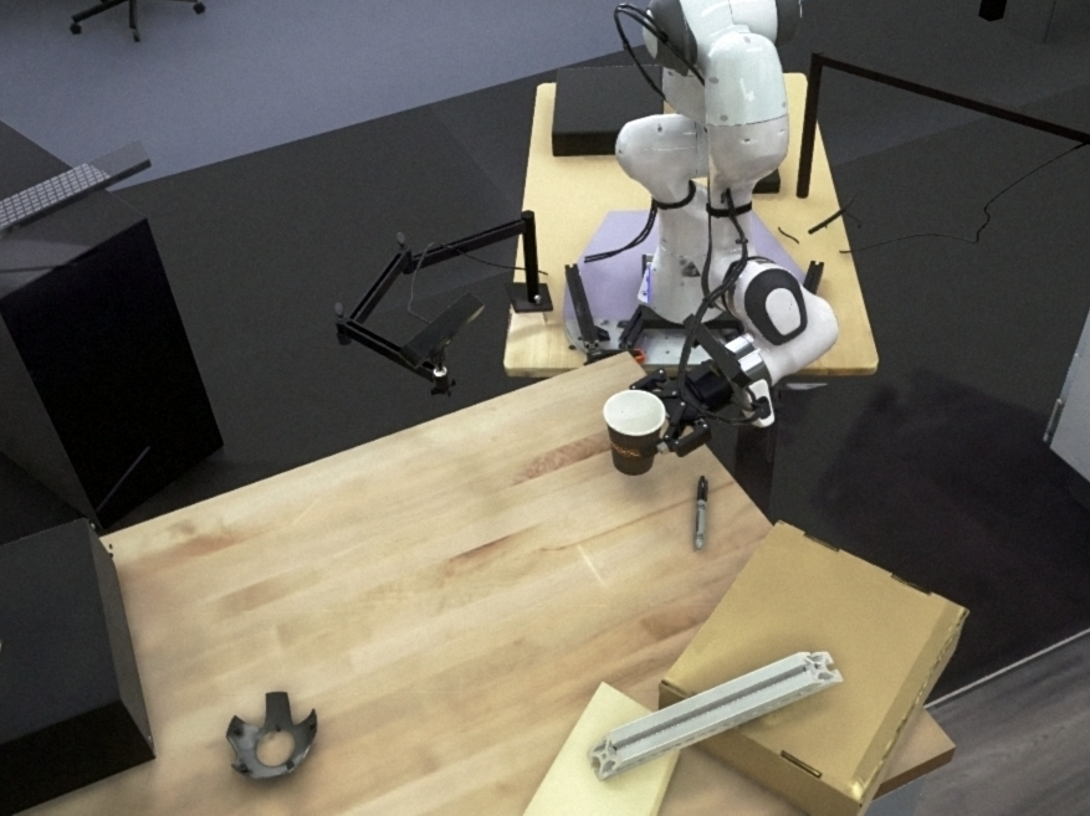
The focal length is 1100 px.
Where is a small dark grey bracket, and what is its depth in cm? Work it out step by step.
Pixel: (276, 712)
Opposite edges: (248, 777), (288, 698)
Apparent span = √((288 - 248)² + (777 - 698)²) = 89 px
True span ≈ 11.1 cm
Distance = focal length × true span / apparent span = 1100 × 11.1 / 89 = 137.2 cm
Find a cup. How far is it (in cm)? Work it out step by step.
Pixel: (633, 430)
Opposite edges: (629, 390), (646, 471)
Apparent span = √((646 - 629)² + (471 - 390)²) = 83 px
True span ≈ 12.5 cm
Distance = focal length × true span / apparent span = 1100 × 12.5 / 83 = 165.7 cm
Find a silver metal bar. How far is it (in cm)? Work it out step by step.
Pixel: (695, 713)
Opposite edges: (590, 762), (832, 662)
Apparent span = √((832 - 590)² + (762 - 662)²) = 262 px
True span ≈ 30.2 cm
Distance = focal length × true span / apparent span = 1100 × 30.2 / 262 = 126.8 cm
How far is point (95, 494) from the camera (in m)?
2.770
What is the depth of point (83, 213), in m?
2.599
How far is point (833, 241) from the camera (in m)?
2.240
